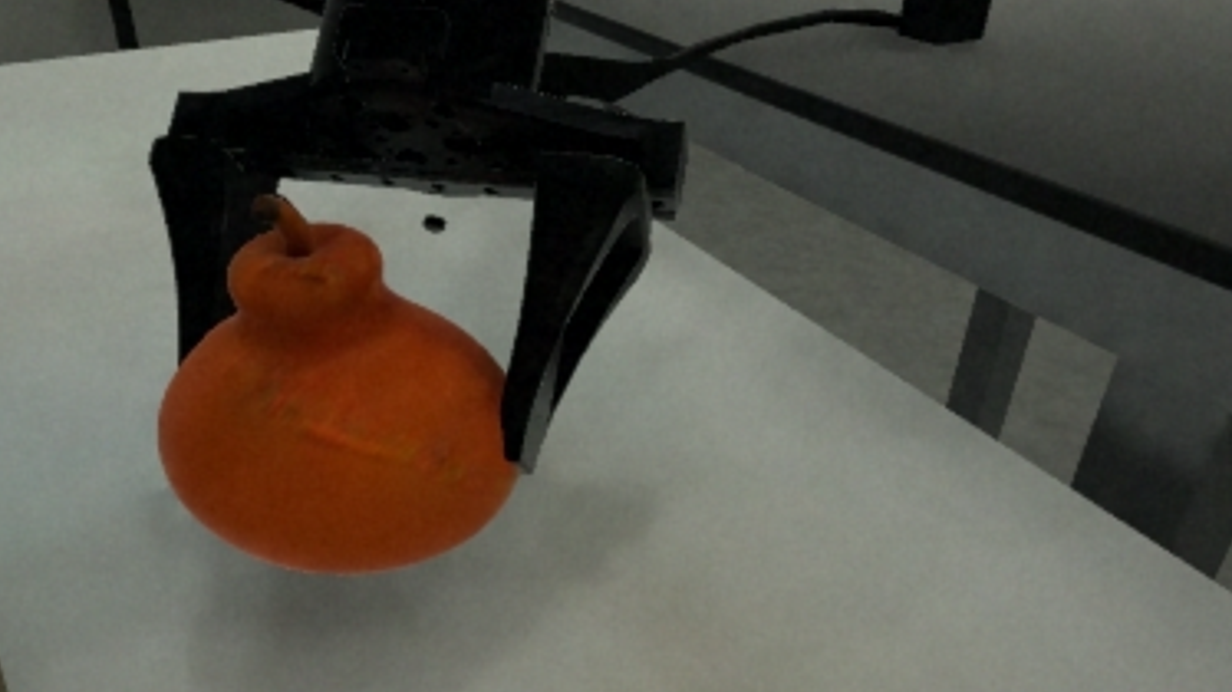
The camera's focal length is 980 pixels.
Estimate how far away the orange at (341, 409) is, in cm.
23.2
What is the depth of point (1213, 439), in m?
0.305
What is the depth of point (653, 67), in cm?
41.9
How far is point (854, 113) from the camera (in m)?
0.397
